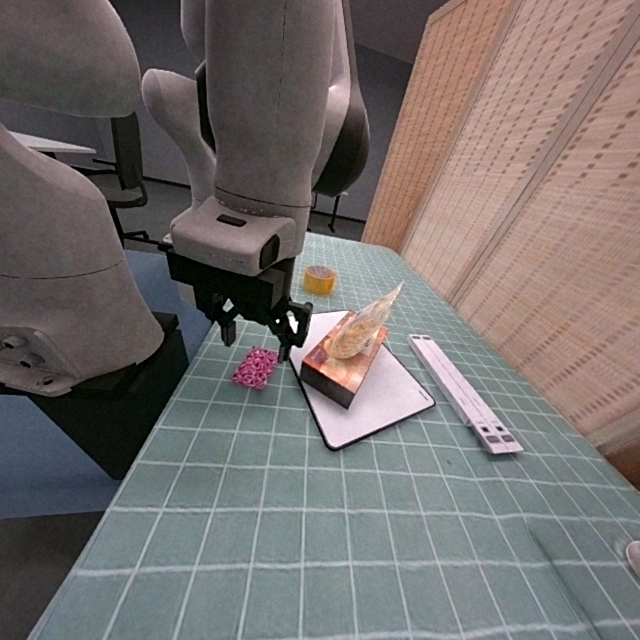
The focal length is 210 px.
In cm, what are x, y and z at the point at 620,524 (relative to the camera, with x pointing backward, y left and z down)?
(-28.3, -40.3, 27.4)

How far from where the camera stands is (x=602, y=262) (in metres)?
0.411

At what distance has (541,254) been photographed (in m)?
0.513

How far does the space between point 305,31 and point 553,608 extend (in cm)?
52.0

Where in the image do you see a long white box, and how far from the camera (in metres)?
[430,357], 0.463 metres

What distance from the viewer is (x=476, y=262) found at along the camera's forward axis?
686mm

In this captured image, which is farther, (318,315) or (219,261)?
(318,315)

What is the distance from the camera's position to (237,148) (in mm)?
150

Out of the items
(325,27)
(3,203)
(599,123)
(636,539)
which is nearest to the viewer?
(325,27)

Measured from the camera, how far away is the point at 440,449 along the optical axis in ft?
1.041

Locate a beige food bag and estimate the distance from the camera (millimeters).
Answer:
(353, 338), 327 millimeters

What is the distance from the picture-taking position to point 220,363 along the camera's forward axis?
0.363 metres

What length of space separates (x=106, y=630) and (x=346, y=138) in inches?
18.33

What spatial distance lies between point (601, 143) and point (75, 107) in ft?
2.817

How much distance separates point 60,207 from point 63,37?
129 mm

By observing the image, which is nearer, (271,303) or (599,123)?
(271,303)

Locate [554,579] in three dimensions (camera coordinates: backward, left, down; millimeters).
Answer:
(-226, -251, 278)

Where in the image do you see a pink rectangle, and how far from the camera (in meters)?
(262,360), 0.384 meters

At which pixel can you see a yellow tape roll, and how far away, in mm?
(325, 278), 597 mm

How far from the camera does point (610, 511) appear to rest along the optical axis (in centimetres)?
29.4

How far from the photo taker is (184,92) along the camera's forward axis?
0.462 meters
